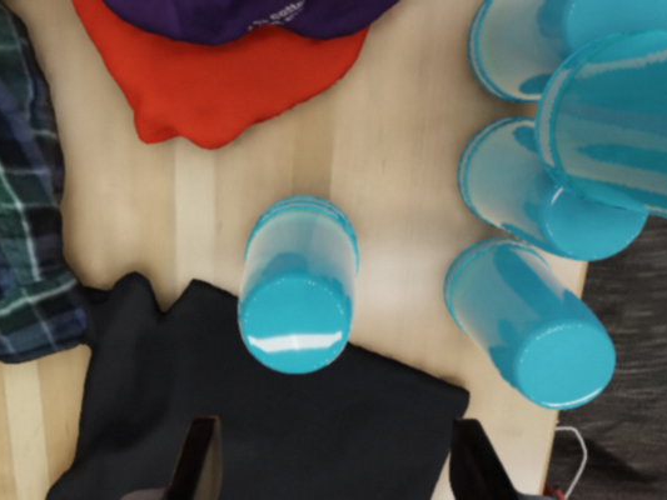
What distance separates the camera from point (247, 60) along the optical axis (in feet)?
1.08

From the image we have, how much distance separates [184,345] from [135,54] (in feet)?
0.62

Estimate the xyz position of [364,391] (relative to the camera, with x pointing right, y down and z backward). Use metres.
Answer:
(0.022, 0.101, -0.399)

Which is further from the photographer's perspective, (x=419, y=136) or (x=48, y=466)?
(x=48, y=466)

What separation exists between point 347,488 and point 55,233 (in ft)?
0.88

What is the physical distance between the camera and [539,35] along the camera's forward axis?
0.26 metres

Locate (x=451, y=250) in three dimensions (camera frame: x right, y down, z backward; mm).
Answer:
(81, 0, -391)

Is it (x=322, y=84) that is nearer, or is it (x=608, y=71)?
(x=608, y=71)

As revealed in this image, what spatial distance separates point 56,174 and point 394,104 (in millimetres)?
222

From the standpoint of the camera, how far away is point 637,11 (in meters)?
0.24

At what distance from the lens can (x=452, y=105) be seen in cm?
36.4

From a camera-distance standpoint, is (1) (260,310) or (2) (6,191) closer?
(1) (260,310)

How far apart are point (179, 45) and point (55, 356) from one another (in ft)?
0.80

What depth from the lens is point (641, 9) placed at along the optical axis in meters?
0.24

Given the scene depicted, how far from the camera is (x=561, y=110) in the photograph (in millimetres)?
229

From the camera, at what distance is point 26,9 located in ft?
1.12

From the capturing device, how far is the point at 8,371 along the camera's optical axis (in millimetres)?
410

